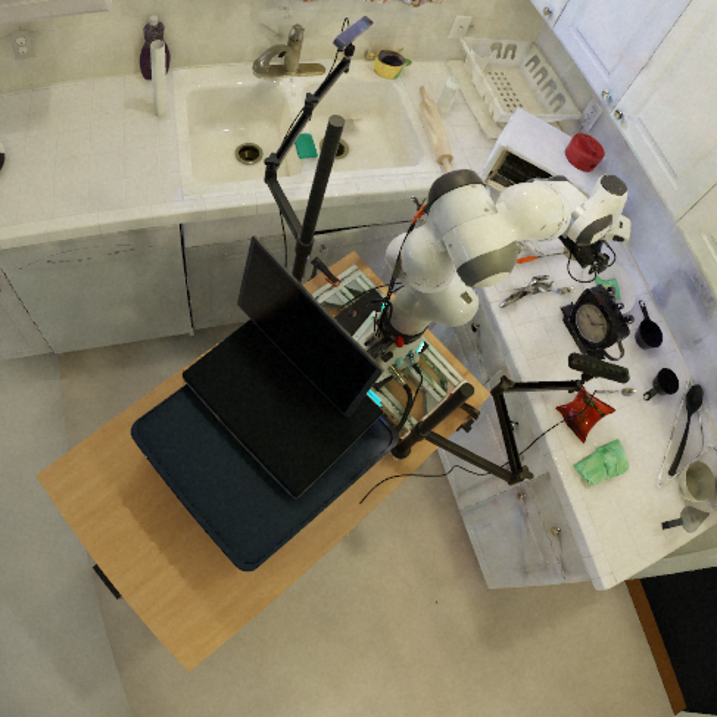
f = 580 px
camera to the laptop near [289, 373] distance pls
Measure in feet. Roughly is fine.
4 feet
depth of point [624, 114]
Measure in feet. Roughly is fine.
4 feet
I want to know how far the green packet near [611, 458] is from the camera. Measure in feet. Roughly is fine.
5 feet
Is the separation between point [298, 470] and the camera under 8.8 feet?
yep
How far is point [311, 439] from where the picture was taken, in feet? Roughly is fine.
4 feet
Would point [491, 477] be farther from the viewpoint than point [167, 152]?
yep
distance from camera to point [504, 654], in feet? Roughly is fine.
7 feet
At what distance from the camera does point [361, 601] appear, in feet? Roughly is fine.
7 feet
